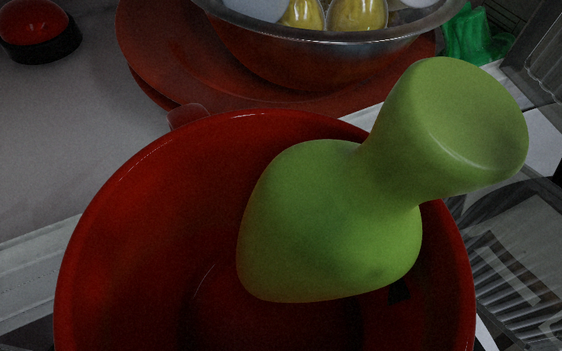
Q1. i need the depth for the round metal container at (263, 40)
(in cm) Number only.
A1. 19.6

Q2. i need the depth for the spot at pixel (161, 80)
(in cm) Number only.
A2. 23.0

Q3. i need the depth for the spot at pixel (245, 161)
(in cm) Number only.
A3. 11.4

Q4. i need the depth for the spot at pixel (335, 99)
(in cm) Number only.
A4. 24.5

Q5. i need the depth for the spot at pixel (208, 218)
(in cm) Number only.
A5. 13.1

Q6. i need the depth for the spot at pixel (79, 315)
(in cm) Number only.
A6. 7.1

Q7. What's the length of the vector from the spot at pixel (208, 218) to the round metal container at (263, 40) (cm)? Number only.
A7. 11.6

